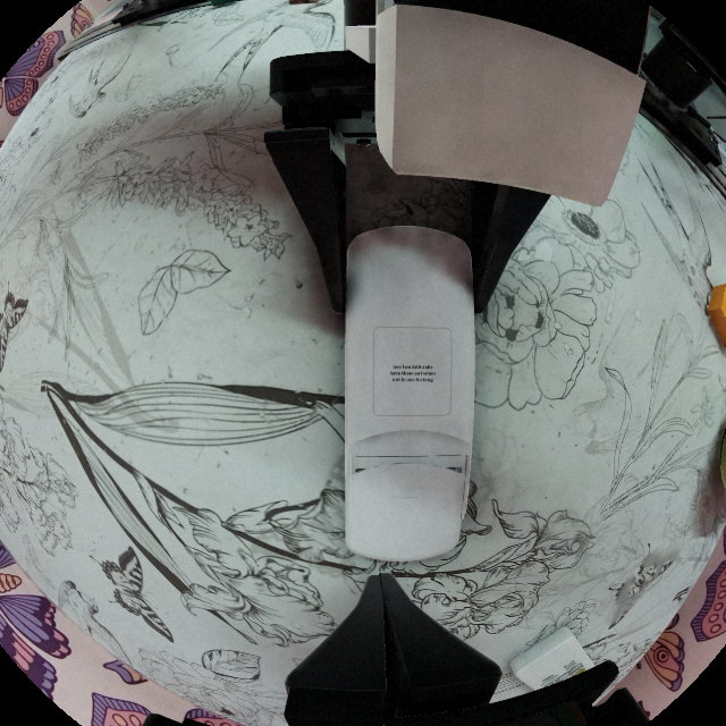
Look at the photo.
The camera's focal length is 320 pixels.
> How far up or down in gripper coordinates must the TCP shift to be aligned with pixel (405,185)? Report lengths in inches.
up: 7.3
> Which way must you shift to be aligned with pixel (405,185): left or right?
right
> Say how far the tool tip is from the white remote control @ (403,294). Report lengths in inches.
4.9
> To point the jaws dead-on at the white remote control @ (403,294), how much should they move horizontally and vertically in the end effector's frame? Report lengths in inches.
right: 0.4 and up: 4.8
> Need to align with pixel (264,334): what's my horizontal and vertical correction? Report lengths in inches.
left: 2.2 and up: 4.1
